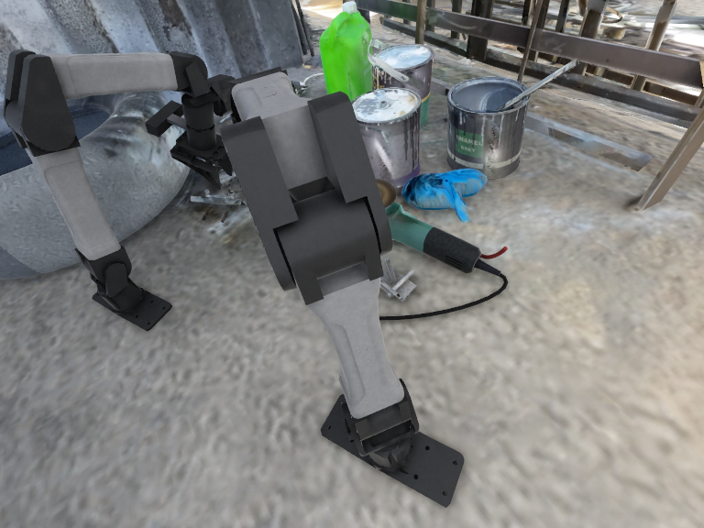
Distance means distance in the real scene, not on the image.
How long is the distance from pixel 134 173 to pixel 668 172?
110.7 cm

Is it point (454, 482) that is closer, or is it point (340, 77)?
point (454, 482)

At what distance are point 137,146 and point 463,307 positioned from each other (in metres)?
0.80

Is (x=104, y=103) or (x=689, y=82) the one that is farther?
(x=104, y=103)

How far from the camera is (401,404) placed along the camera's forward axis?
411 mm

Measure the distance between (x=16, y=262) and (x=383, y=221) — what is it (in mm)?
927

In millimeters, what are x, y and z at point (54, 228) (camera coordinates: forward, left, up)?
(773, 634, 75)

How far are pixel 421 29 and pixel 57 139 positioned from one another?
93.0 cm

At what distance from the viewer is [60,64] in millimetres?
515

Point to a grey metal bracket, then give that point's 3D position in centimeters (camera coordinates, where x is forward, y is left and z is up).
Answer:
[403,291], at (68.1, -9.7, -5.1)

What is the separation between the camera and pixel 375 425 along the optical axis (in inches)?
16.66

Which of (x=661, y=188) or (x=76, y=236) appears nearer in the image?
(x=76, y=236)

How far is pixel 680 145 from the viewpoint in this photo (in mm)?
647

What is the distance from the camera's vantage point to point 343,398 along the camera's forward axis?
0.57 meters

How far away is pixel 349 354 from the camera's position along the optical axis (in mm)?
339

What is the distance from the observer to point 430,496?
0.47m

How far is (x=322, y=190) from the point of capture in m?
0.55

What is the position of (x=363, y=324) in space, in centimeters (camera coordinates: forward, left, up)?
(31.9, -1.0, -5.4)
